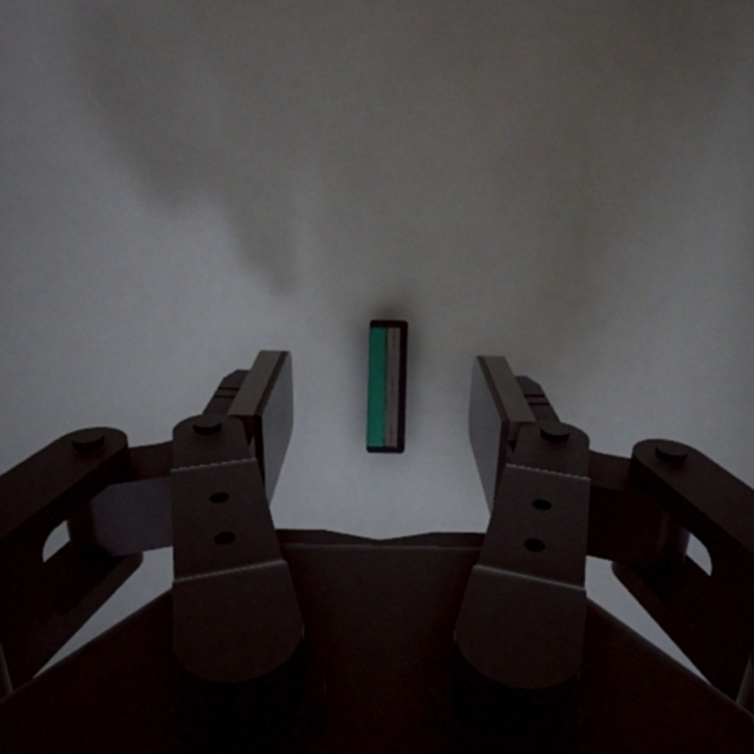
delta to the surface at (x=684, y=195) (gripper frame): right 9 centimetres, then up 4 centimetres, then forward 6 centimetres
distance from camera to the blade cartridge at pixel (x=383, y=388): 19 centimetres
